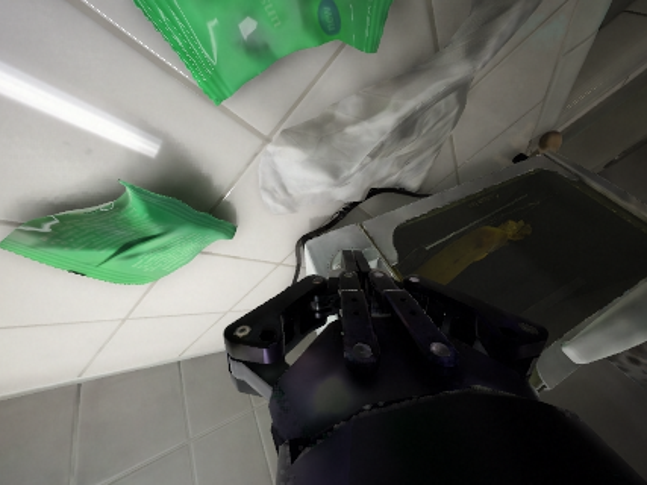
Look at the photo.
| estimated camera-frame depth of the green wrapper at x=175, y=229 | 13.4 centimetres |
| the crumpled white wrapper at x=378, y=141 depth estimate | 13.1 centimetres |
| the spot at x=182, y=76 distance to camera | 9.8 centimetres |
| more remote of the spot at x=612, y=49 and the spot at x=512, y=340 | the spot at x=612, y=49 |
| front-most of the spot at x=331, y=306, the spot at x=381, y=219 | the spot at x=331, y=306 |
